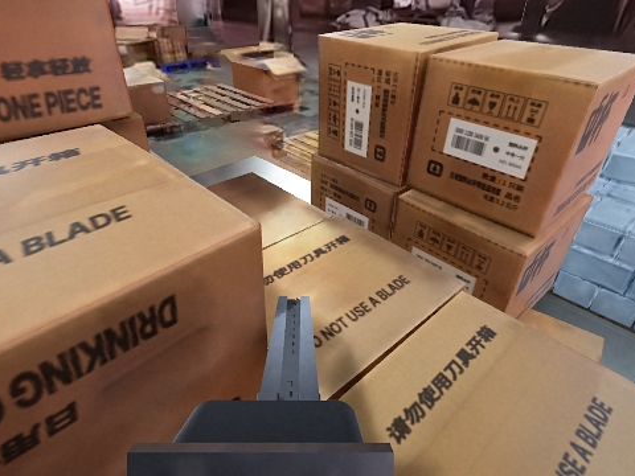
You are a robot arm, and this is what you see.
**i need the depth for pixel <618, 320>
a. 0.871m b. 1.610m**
b

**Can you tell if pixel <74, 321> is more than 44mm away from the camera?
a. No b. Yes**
b

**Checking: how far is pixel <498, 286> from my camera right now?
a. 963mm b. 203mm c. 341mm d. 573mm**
c

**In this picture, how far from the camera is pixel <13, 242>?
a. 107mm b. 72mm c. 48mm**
a

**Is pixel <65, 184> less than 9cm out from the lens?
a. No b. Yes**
a

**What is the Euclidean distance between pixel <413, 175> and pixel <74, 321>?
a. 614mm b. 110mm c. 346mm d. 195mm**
c

